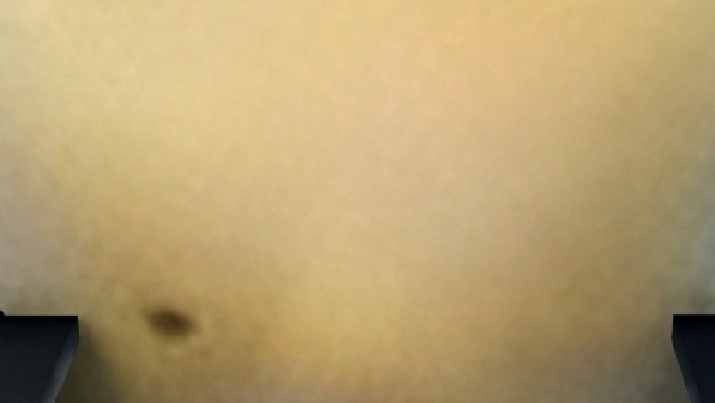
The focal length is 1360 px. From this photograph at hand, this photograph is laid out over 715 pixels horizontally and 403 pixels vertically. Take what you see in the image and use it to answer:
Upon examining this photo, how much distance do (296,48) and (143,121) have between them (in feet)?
0.056

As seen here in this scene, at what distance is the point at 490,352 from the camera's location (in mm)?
144

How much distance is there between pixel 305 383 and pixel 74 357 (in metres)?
0.025

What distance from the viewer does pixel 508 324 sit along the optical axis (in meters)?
0.142

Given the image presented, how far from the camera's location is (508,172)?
0.134m

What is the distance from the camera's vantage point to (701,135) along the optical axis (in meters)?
0.132

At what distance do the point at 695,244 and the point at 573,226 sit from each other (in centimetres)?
1.3

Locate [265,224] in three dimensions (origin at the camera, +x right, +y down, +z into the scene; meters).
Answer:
(-0.009, 0.002, 0.138)

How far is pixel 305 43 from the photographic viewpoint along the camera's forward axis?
0.129 meters

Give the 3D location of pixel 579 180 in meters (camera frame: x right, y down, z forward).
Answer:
(0.022, -0.002, 0.135)

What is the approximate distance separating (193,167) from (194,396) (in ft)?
0.089

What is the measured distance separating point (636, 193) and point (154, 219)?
4.9cm

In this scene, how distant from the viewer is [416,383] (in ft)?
0.479

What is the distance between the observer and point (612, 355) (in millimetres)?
143

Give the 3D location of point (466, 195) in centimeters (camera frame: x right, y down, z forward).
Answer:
(1.1, -0.1, 13.6)

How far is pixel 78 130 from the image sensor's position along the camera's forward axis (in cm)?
13.4

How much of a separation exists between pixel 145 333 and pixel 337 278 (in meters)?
0.021

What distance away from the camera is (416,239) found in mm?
138
